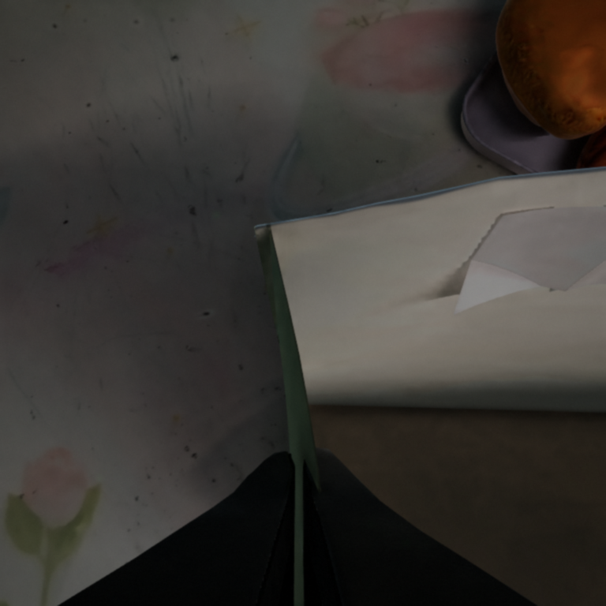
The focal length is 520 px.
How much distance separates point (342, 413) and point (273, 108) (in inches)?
9.11

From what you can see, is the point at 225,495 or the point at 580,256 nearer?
the point at 580,256

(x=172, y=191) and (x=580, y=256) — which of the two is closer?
(x=580, y=256)

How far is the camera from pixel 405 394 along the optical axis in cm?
28.5

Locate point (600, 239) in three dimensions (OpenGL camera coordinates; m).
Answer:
(0.058, 0.012, -0.100)

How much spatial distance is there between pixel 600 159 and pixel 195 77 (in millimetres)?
296

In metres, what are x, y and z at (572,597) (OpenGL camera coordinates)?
(0.154, -0.168, -0.296)

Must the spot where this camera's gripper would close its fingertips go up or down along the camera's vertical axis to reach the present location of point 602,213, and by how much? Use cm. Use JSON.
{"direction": "up", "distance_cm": 4.9}

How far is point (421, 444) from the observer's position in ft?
1.05

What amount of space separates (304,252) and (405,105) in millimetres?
340

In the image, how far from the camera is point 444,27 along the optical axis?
1.345 ft

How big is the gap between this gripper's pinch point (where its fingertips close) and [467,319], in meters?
0.08

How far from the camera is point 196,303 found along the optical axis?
35.1 centimetres

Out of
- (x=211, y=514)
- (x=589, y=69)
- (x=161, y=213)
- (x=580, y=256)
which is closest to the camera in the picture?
(x=211, y=514)

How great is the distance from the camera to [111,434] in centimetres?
32.8

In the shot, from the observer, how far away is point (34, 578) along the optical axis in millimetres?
306

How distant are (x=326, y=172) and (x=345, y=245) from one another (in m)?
0.30

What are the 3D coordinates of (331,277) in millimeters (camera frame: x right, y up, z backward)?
(6, 5, -107)

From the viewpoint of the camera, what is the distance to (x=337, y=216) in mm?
80

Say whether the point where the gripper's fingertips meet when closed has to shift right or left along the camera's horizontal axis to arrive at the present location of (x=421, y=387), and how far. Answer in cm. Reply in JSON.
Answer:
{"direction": "right", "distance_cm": 6.1}

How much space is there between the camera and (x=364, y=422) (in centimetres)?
32.5

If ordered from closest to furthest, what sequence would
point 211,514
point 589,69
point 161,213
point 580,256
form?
1. point 211,514
2. point 580,256
3. point 589,69
4. point 161,213

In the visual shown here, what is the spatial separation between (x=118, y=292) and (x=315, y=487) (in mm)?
313

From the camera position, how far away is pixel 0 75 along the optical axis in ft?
1.33

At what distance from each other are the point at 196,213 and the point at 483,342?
247 mm

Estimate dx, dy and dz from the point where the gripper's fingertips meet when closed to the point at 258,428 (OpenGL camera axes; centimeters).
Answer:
(-2.8, -4.7, -23.2)

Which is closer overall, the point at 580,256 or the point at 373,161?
the point at 580,256
